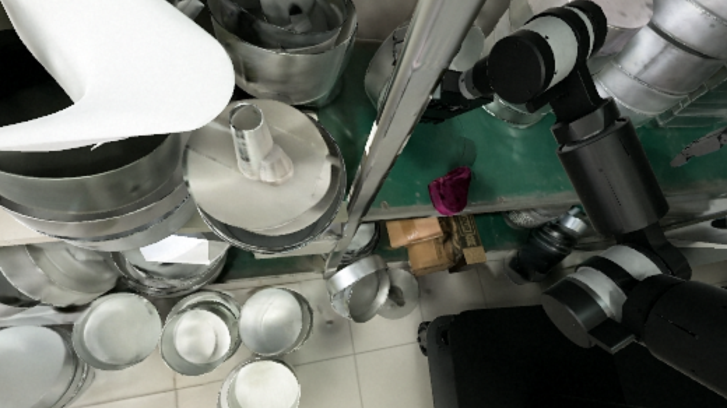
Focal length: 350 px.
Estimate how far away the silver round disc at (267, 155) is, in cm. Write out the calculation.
Physical size ≈ 19.7 cm
Opposite edges: (232, 226), (292, 107)
Size in the image = √((292 - 232)² + (226 - 107)²) = 133 px
Depth = focal length × physical size / size in the image = 350 × 19.7 / 133 = 51.8 cm
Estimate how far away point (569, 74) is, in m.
0.35
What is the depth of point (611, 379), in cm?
109.7
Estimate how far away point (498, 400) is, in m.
0.99
